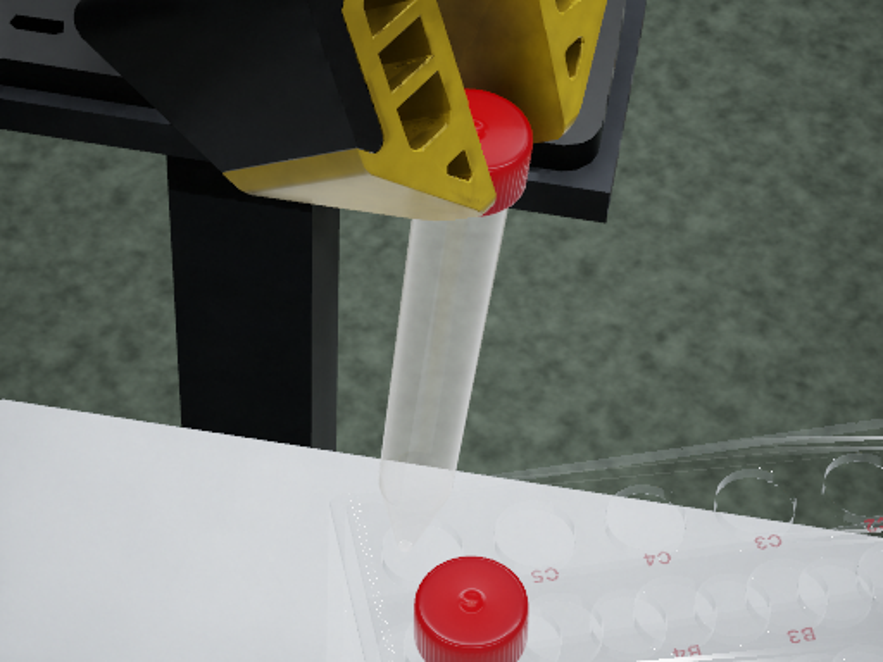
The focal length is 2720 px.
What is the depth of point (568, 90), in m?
0.459
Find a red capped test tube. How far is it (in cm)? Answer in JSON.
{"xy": [428, 333], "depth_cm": 48.9}
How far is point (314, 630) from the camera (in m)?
0.634
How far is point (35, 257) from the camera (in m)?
1.507
